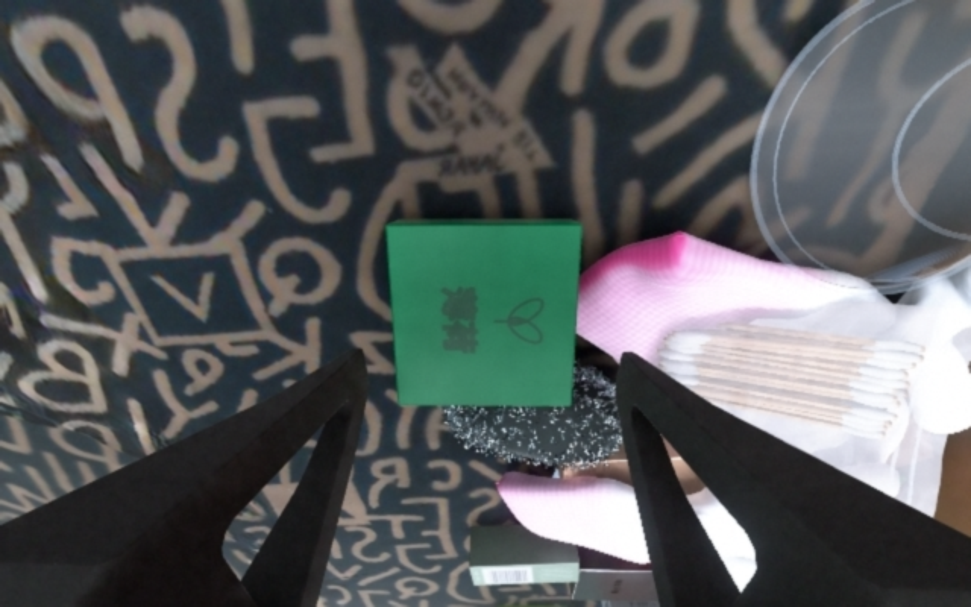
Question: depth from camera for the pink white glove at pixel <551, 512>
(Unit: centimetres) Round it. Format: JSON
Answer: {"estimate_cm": 19}

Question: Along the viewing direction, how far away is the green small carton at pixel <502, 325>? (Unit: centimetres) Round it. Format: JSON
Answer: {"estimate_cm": 13}

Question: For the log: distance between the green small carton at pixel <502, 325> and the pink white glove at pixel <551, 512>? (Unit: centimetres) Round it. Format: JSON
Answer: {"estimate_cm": 10}

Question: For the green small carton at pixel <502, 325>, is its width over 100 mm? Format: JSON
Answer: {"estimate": false}

